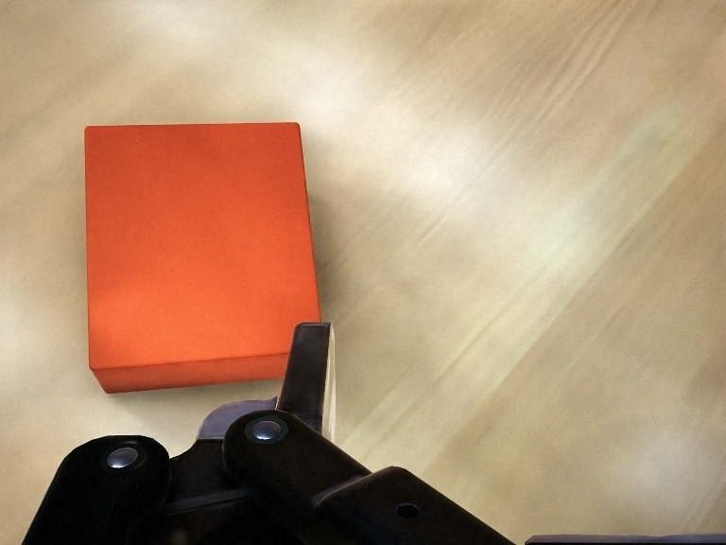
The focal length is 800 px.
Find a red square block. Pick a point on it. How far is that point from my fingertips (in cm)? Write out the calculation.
Where the fingertips would meet: at (525, 339), depth ≈ 16.6 cm
Red square block: at (175, 315), depth ≈ 22.6 cm
Ahead = object depth − fingertip depth = 22.6 − 16.6 = 6.0 cm
Right of the fingertips ≈ -8.7 cm
Down from the fingertips ≈ -0.2 cm
Straight-line distance = √(ahead² + right² + down²) = √(6.0² + (-8.7)² + (-0.2)²) = 10.6 cm
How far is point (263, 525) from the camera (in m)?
0.11
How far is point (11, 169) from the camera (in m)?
0.27
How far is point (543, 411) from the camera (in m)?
0.28
